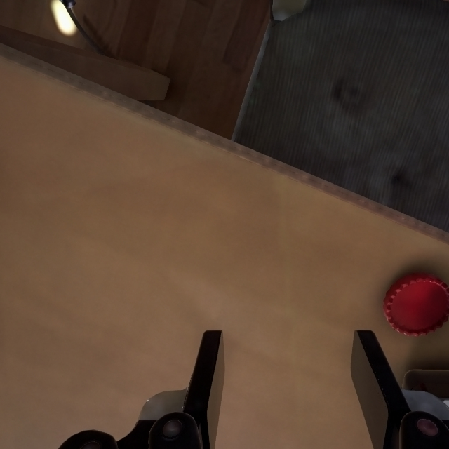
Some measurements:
Question: Grasp planning: width of the red token seen at column 412, row 311?
(A) 0.032 m (B) 0.047 m
Answer: A

Question: What is the distance between the camera and the red token seen at column 412, row 311?
(A) 0.165 m (B) 0.097 m
Answer: A

